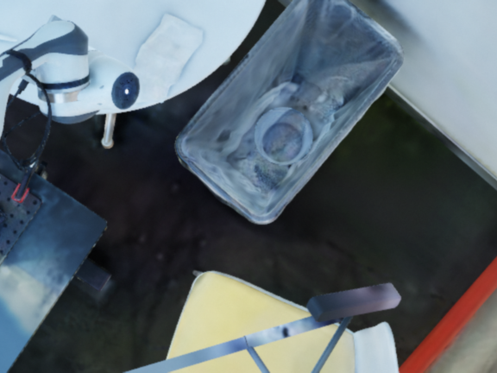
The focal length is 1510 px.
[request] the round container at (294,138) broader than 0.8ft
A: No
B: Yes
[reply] A
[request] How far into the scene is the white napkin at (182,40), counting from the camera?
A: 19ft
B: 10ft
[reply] B
